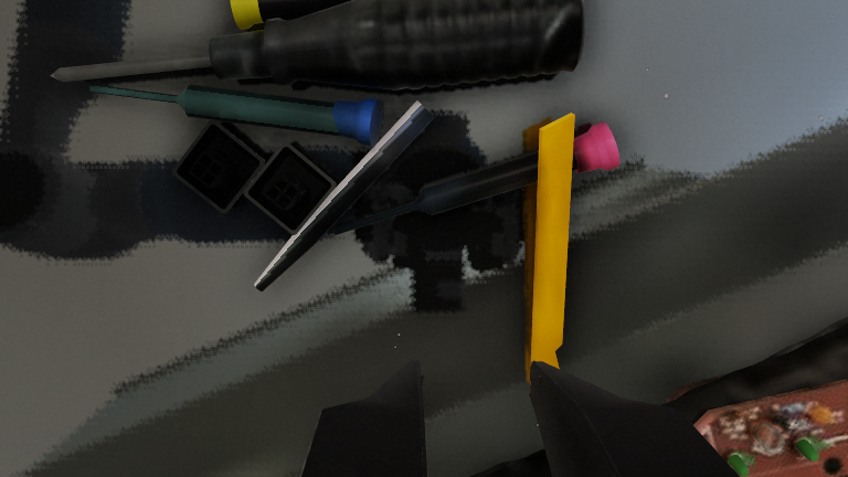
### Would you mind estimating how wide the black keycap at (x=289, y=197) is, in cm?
It measures about 1.7 cm.

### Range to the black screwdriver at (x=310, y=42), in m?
Estimated at 0.129 m.

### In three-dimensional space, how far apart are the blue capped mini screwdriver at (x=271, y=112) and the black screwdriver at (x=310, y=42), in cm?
Straight line: 2.0 cm.

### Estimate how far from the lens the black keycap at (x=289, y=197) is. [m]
I'd say 0.139 m.

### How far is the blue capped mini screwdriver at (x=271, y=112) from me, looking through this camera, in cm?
Estimated at 13.9 cm.

